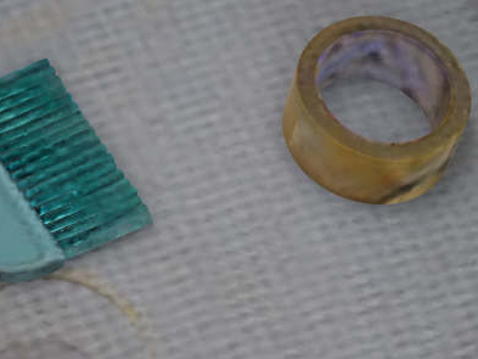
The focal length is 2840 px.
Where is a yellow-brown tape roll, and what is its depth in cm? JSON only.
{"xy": [329, 164], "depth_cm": 159.1}
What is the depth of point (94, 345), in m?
1.534
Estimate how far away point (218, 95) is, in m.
1.633
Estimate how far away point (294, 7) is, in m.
1.675
